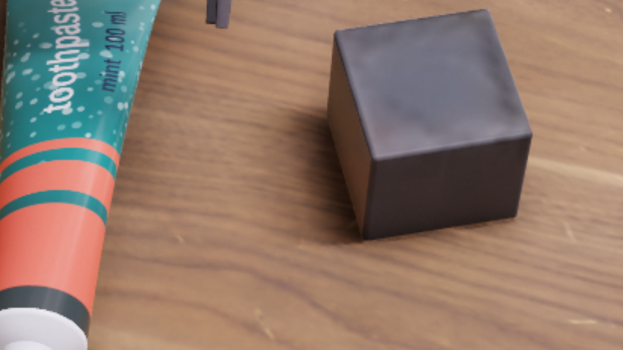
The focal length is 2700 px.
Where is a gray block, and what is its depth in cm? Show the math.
Pixel: (417, 100)
Opposite edges: (412, 19), (445, 227)
Apparent size = √((445 - 412)² + (227 - 19)²) = 211 px
Real size ≈ 7.1 cm
Depth = focal length · real size / apparent size = 2700 · 7.1 / 211 = 90.9 cm
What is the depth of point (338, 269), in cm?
90.8
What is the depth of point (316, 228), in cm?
91.9
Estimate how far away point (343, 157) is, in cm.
92.7
